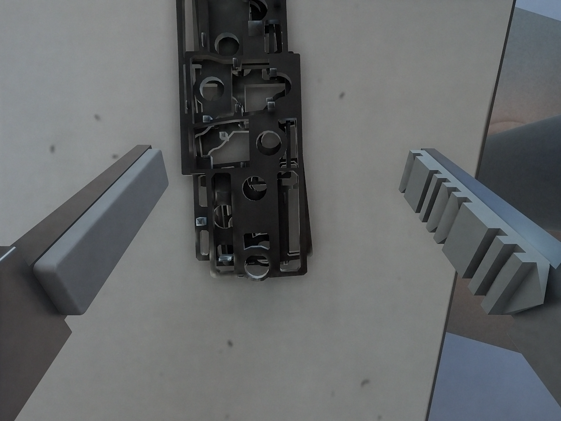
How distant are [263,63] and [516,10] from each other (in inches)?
24.46

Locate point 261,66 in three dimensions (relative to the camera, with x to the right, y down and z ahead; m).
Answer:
(-0.008, -0.058, 0.115)

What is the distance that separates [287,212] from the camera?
0.410 feet

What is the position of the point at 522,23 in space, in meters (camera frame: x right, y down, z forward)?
(0.413, -0.319, 0.487)

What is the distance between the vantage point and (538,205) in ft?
1.160

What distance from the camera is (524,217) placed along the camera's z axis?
0.050 metres

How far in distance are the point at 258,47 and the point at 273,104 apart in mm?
24

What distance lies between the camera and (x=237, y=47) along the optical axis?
4.79 inches

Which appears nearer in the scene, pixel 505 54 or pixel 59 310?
pixel 59 310

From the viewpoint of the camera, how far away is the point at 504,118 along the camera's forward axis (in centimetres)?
49.3

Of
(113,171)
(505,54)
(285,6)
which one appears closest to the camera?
(113,171)

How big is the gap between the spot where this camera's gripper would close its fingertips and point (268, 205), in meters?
0.035

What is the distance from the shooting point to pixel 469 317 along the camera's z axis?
0.506 metres

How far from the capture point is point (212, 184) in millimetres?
113

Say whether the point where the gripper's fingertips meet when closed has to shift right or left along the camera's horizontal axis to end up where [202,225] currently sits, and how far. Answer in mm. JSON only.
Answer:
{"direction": "left", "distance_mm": 33}

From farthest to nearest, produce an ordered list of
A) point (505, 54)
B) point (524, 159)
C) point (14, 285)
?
point (505, 54)
point (524, 159)
point (14, 285)

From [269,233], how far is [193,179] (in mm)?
38

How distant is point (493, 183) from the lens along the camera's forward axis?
0.413m

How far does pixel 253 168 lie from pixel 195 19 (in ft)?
0.230

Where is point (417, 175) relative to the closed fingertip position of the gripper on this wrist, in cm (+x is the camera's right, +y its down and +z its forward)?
(3.3, 0.3, -0.8)

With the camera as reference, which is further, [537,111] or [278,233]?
[537,111]

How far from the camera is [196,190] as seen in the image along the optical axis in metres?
0.116

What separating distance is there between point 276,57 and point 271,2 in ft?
0.067

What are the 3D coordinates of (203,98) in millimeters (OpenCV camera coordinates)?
(-31, -45, 114)

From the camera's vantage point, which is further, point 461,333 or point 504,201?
point 461,333

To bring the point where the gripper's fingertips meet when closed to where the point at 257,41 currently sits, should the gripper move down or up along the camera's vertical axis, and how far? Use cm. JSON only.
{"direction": "up", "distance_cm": 5.3}

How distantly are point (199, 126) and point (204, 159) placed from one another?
0.49 inches
